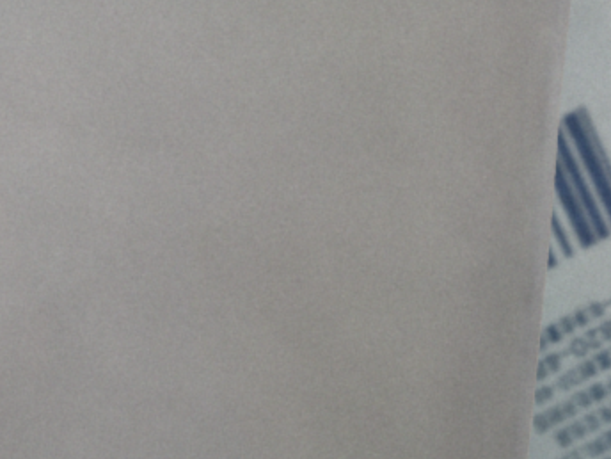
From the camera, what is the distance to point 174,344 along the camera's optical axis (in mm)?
135

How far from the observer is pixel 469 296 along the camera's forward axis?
13.8 cm

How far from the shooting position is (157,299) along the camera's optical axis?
0.133 m

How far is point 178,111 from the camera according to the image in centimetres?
12.9

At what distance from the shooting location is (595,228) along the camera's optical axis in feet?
0.823

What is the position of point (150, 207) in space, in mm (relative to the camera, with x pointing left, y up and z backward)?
(14, 2, -131)

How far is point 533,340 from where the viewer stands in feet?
0.460

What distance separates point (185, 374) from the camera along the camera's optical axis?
0.445 ft

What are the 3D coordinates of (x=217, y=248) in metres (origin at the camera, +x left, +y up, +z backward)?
(0.008, -0.002, -0.133)

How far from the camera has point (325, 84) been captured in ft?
0.429

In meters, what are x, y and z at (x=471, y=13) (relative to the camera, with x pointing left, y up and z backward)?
(-0.014, 0.018, -0.131)

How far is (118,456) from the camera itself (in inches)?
5.38
